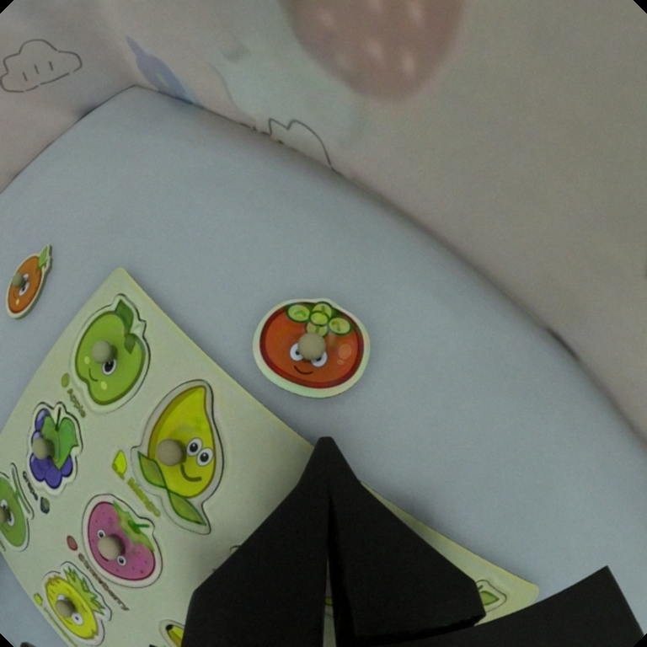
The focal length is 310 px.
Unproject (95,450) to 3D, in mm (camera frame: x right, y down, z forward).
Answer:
(-114, 63, 116)

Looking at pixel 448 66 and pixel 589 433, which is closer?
pixel 448 66

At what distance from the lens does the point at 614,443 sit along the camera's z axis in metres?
0.12

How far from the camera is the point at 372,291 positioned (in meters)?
0.15

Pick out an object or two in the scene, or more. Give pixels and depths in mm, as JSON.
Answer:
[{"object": "wooden fruit puzzle board", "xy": [275, 464], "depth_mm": 117}, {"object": "green apple", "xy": [116, 359], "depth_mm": 133}]

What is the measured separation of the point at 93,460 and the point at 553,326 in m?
0.25

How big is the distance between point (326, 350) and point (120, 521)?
133 millimetres

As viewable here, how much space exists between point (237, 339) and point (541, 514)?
0.18 m

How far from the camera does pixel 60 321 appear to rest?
15.0cm

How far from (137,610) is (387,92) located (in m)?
0.26

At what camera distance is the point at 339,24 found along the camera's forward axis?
0.235 feet

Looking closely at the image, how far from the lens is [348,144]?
150 millimetres

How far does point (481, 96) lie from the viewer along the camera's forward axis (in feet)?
0.22

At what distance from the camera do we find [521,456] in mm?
121

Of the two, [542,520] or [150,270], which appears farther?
[150,270]

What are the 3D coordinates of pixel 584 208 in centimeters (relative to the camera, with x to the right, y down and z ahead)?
(8.5, -3.7, 7.0)

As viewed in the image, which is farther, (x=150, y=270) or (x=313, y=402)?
(x=150, y=270)

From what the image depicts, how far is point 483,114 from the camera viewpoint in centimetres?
7.4
